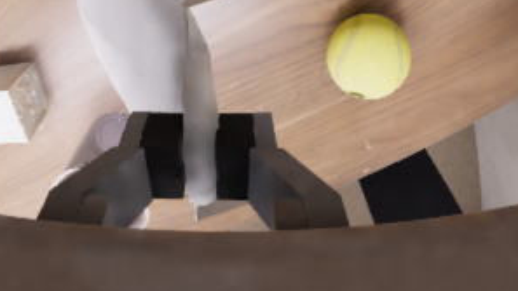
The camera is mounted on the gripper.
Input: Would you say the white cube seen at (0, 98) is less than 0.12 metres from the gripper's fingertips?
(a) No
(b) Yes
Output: a
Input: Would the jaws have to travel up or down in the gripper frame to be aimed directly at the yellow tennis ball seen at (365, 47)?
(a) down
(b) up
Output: a
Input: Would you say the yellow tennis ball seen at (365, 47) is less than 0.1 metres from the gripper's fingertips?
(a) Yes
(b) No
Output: b
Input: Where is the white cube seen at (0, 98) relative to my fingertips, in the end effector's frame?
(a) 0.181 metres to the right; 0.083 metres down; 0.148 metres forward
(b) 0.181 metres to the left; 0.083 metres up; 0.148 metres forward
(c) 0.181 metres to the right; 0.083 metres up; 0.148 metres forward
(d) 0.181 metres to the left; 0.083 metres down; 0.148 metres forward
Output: d
